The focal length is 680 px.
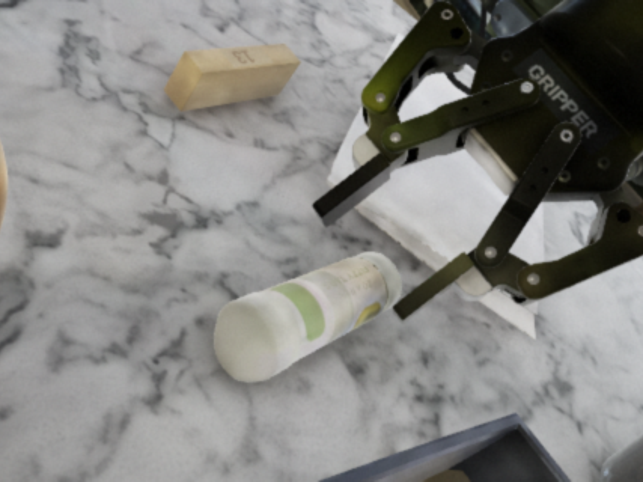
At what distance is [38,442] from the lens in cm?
20.0

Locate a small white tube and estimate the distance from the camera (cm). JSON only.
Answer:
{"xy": [250, 348], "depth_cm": 23.7}

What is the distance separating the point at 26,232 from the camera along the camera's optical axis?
24.1cm

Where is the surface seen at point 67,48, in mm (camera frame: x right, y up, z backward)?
(-115, 87, -311)

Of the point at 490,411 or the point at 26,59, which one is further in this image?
the point at 490,411

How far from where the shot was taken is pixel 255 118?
0.359 metres

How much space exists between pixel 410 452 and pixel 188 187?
209 mm

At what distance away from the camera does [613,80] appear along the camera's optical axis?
0.873 feet

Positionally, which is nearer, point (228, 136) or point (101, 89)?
point (101, 89)

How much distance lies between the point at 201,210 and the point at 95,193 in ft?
0.148

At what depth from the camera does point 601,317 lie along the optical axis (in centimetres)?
43.6

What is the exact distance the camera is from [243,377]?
0.243 meters

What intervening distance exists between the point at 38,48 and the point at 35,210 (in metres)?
0.092

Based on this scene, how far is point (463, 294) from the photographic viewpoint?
0.279 meters

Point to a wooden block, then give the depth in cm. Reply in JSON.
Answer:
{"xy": [211, 86], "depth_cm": 32.7}

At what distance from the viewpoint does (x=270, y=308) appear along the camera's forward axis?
0.770ft

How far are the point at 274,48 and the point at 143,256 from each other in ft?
0.500

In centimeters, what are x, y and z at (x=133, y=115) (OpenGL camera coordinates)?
(-8.4, 5.6, -30.9)
